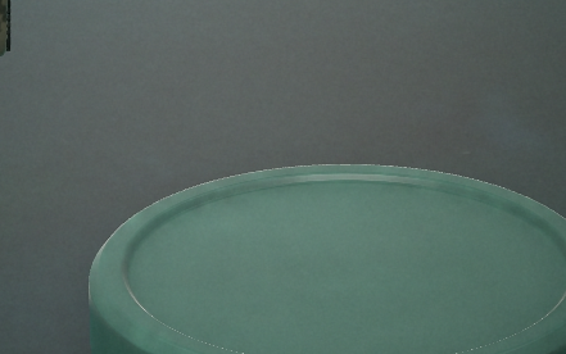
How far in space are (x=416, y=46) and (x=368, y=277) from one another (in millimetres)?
138

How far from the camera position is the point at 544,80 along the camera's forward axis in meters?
0.610

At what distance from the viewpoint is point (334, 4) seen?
0.646m

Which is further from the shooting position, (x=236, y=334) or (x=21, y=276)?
(x=21, y=276)

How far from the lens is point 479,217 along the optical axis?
1.684 ft

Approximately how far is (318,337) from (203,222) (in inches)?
1.69

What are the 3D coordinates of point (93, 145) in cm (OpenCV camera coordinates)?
(-3.3, -0.5, 58.4)

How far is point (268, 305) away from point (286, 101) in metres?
0.120

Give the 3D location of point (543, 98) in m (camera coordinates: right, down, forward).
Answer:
(0.046, -0.014, 0.602)

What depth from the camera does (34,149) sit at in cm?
58.2

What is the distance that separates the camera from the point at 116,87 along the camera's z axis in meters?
0.608

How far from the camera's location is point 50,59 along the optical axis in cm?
62.1

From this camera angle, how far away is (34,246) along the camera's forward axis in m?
0.546

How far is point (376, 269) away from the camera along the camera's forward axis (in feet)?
1.628

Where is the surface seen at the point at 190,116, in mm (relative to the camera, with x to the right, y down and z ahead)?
(-16, -11, 596)

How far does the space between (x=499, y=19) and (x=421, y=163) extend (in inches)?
2.75

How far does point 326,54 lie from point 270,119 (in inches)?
1.28

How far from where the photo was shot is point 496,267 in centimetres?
49.7

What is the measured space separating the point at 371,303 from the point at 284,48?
14.6 centimetres
